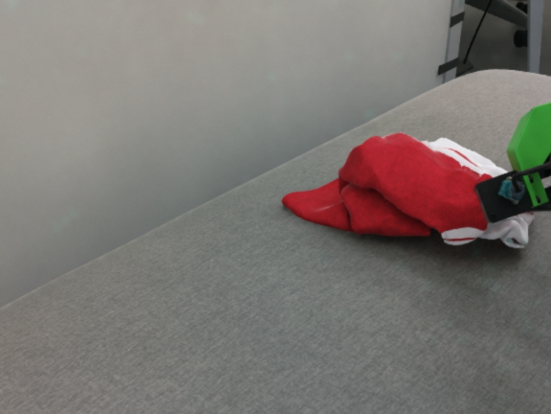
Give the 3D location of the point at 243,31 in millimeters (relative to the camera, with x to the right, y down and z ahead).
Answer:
(-45, -246, 1017)

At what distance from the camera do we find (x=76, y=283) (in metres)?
0.675

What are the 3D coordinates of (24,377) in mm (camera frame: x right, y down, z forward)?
(-190, 128, 557)

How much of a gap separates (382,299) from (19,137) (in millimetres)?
475

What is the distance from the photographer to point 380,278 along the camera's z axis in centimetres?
63.4

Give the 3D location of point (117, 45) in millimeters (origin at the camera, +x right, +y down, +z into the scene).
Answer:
(-191, -195, 887)

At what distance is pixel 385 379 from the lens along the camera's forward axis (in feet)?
1.748

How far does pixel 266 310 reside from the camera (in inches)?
23.72

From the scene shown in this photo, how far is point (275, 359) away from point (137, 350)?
0.109 metres

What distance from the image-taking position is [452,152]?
0.678 meters

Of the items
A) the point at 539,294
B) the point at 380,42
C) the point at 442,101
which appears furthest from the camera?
the point at 380,42

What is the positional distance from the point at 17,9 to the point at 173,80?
0.230m

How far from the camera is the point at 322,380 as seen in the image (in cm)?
53.1

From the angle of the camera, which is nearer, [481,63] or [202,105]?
[202,105]

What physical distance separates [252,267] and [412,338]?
0.540ft

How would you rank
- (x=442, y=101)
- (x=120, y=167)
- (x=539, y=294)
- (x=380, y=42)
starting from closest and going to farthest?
(x=539, y=294) < (x=120, y=167) < (x=442, y=101) < (x=380, y=42)

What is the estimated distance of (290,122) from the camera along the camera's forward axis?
115.4cm

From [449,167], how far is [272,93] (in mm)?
492

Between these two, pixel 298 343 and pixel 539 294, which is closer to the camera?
pixel 298 343

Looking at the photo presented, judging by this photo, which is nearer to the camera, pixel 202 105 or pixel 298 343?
pixel 298 343

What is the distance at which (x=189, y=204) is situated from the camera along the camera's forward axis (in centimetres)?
106.7

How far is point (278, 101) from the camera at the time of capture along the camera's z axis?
111.8cm

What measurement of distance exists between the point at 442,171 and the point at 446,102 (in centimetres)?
41.8
